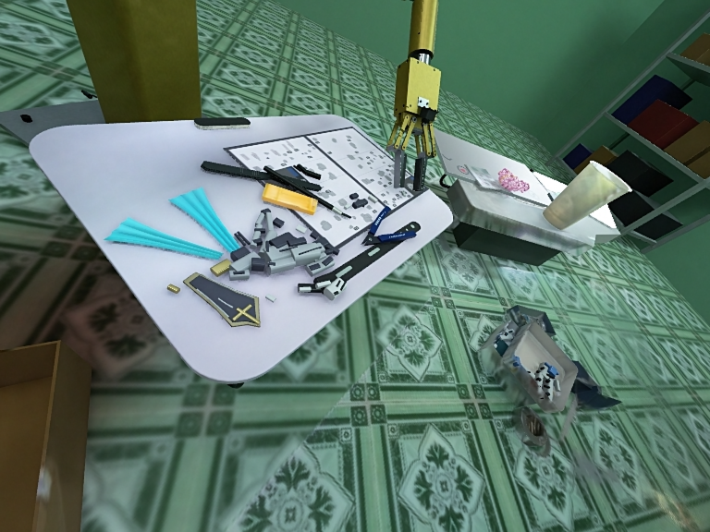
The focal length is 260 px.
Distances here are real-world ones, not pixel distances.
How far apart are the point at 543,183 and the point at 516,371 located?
95.8 centimetres

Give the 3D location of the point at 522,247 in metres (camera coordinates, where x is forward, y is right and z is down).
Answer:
(1.103, 0.712, -0.076)

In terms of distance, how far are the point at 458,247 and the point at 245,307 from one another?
0.951 m

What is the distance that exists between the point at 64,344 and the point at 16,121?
0.637 metres

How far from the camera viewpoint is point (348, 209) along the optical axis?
475 millimetres

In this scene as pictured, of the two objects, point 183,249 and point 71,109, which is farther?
point 71,109

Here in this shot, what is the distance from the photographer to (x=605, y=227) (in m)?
1.206

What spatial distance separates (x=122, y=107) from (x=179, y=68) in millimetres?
157

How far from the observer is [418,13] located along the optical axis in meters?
0.491

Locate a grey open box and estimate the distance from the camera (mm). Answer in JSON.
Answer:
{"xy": [531, 343], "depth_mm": 782}

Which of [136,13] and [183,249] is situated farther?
[136,13]

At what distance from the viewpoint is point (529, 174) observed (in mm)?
1191

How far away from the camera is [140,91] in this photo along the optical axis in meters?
0.540

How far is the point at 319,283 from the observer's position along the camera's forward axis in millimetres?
336

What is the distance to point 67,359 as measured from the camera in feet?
1.159

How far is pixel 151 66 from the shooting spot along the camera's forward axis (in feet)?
1.726

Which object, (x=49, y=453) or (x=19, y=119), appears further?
(x=19, y=119)

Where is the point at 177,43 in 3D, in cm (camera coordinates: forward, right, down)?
(54.1, -37.0, -46.3)
